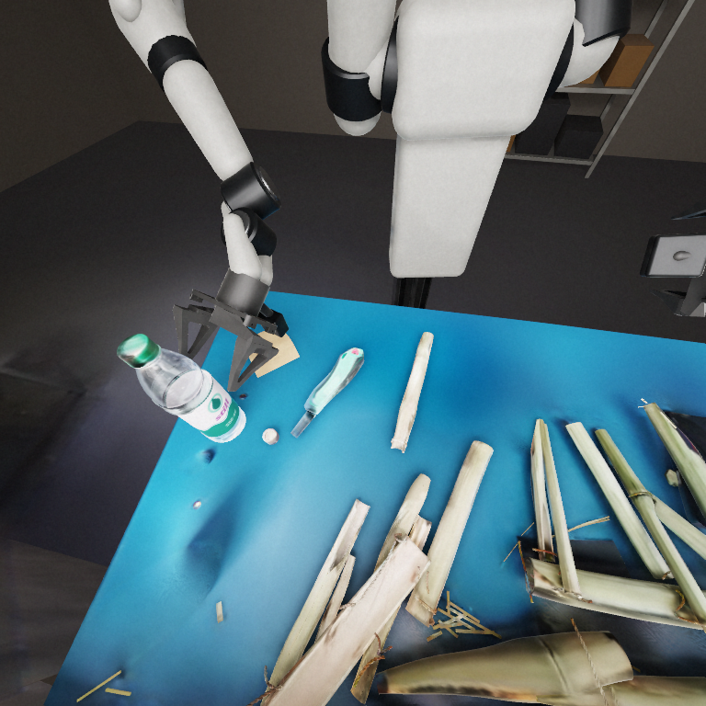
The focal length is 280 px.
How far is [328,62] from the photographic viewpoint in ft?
1.238

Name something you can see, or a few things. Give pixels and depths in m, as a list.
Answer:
- clear water bottle [158,378]: 0.307 m
- pale bamboo stick [440,557]: 0.330 m
- split bamboo cane [312,612]: 0.314 m

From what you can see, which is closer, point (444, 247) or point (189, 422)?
point (189, 422)

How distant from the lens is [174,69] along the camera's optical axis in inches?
13.02

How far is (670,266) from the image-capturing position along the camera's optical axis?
285mm

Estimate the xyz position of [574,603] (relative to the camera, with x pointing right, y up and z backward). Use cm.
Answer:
(23.8, -27.0, -30.4)

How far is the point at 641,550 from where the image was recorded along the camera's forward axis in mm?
332

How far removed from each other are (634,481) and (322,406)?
43.3 centimetres

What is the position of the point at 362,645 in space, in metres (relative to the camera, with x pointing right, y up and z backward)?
(0.010, -0.302, -0.291)

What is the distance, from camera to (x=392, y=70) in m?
0.355

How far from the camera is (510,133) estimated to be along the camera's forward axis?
40.0 cm

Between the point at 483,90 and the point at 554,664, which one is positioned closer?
the point at 554,664

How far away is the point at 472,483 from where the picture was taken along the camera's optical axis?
373 millimetres

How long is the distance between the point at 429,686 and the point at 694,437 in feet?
1.579

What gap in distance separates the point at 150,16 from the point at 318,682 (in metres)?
0.735

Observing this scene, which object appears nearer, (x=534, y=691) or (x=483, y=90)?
(x=534, y=691)

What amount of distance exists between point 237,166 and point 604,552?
66.7 cm

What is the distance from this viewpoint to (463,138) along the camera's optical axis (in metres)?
0.423
